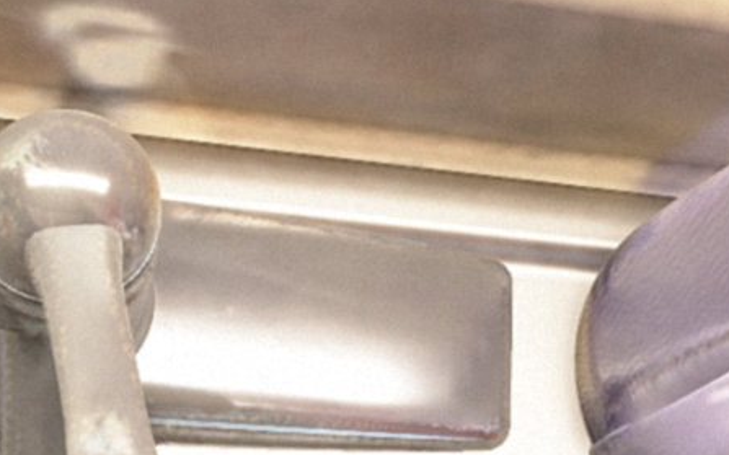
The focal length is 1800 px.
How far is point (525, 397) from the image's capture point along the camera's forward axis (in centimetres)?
49.6

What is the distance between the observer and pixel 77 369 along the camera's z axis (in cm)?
34.5

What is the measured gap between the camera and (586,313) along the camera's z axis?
0.488m

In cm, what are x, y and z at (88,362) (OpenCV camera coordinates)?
(-5.2, 2.6, 34.6)

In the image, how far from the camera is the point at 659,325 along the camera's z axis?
438 mm

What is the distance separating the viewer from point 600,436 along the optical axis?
0.475 m

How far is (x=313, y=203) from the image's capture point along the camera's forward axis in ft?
1.634

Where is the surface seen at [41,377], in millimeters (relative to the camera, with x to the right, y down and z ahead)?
(-72, 34, 412)

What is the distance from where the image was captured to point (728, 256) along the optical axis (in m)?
0.407

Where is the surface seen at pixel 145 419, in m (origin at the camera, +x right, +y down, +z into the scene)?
(-0.041, 0.036, 0.339)

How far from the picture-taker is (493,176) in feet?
1.688

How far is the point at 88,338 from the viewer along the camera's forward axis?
1.153ft
